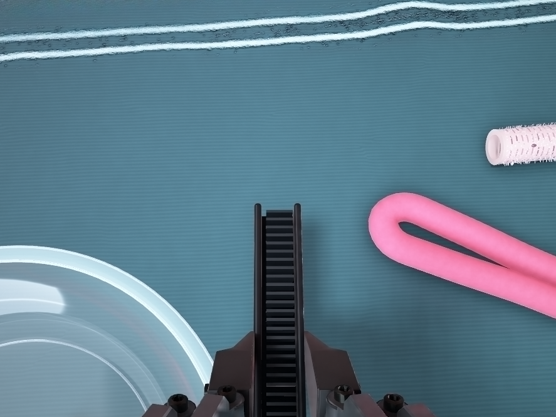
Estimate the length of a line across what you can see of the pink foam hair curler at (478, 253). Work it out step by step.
Physical size ≈ 3.7 cm
Opposite edges: (467, 286), (488, 225)
Size in pixels = √((488 - 467)² + (286 - 225)²) = 65 px
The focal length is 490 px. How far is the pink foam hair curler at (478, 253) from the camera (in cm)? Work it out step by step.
Distance = focal length × physical size / size in pixels = 490 × 3.7 / 65 = 27.9 cm
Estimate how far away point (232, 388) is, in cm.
13.4
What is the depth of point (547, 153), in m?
0.290
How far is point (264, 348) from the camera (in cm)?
20.4
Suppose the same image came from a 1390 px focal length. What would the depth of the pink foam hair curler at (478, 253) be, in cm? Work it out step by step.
Distance = focal length × physical size / size in pixels = 1390 × 3.7 / 65 = 79.1 cm
